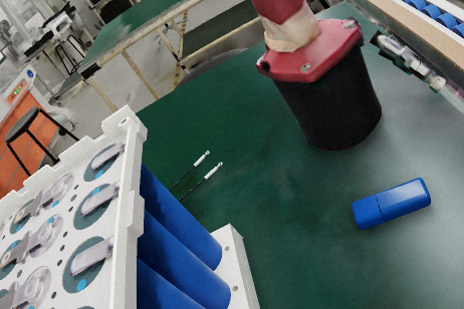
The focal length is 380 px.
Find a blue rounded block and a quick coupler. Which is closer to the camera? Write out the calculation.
Blue rounded block: pixel (402, 203), depth ≈ 27.0 cm
Quick coupler: pixel (403, 57), depth ≈ 31.6 cm
Depths: 27.0 < 31.6
Closer: blue rounded block
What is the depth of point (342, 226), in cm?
29.8
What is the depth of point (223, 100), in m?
0.53
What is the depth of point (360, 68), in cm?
32.3
